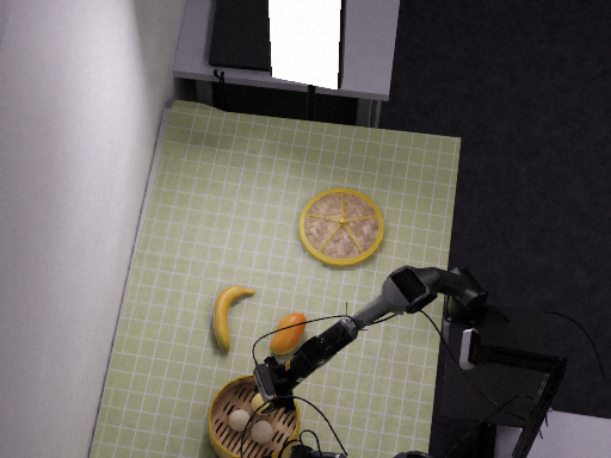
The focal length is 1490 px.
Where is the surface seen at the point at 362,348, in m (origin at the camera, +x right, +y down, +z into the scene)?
(0.141, 0.297, 3.695)

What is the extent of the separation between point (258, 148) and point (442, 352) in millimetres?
969

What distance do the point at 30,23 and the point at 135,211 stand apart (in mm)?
1354

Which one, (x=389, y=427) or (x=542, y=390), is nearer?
(x=542, y=390)

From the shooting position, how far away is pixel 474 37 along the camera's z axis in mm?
5044

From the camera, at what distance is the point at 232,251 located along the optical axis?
381.4cm

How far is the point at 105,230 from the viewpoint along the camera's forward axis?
11.193ft

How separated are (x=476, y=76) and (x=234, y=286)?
158.5cm

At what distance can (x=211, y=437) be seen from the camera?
3516 millimetres

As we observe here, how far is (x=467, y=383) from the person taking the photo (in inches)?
143.95

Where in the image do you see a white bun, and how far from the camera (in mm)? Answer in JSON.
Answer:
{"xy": [264, 433], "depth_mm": 3521}

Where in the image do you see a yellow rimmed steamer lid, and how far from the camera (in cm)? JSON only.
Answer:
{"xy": [351, 206], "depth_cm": 384.7}

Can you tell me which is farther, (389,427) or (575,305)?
(575,305)

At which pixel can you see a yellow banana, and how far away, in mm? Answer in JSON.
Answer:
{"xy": [230, 296], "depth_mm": 3721}

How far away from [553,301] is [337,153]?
3.361 feet

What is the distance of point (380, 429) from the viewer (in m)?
3.597

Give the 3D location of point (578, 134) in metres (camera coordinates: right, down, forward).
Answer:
(0.892, -0.310, 4.874)

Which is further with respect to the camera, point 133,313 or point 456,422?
point 456,422

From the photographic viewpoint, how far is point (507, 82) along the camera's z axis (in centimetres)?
496.2

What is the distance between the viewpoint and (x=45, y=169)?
272.9 centimetres
